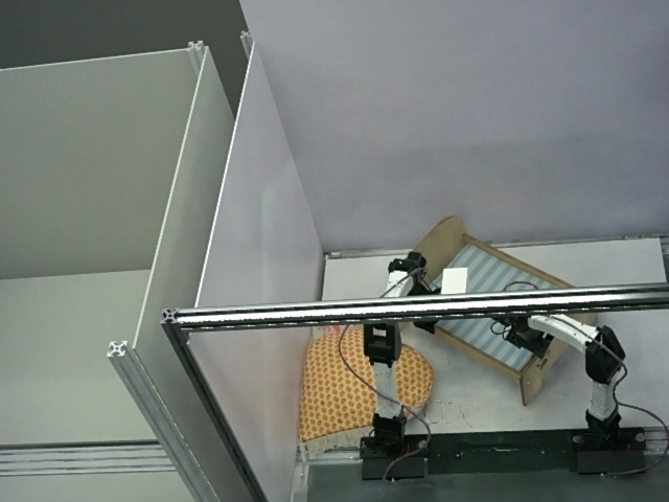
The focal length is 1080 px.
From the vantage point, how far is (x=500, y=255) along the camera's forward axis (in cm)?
343.4

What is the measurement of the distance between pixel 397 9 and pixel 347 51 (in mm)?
205

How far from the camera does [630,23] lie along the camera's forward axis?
9.575 feet

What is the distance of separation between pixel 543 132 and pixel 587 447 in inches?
36.71

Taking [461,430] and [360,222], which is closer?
[461,430]

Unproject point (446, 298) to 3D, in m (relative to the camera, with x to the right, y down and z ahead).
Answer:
(0.232, 0.098, 2.240)

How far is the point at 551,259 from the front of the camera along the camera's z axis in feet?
11.578

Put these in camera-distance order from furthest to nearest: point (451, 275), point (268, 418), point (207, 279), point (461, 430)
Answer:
point (461, 430)
point (268, 418)
point (207, 279)
point (451, 275)

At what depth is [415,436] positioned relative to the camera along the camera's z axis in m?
3.173

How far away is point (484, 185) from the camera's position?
343.9cm

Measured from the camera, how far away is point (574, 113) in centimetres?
317.8

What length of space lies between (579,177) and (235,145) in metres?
1.160

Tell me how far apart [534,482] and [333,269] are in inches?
41.29

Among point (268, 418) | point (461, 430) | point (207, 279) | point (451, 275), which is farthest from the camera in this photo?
point (461, 430)

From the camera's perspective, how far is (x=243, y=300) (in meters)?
2.808

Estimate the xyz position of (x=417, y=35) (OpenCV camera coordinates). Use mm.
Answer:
(231, -599, 3008)

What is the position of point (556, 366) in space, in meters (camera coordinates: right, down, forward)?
(0.668, 0.347, 3.259)

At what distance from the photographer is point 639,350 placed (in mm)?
3237

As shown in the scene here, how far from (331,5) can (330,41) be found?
123 millimetres

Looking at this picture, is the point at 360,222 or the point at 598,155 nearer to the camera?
the point at 598,155

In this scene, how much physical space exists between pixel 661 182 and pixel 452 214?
66.4 cm

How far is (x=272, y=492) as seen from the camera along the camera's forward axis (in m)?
2.965
